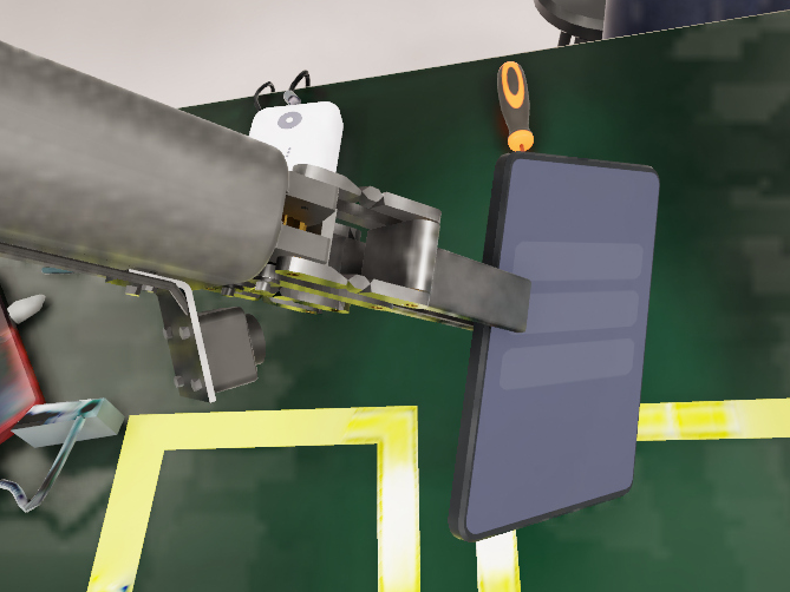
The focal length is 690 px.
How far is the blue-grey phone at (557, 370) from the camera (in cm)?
29.6
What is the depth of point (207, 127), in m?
0.178
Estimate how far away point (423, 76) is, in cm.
59.7
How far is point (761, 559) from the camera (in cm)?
33.1
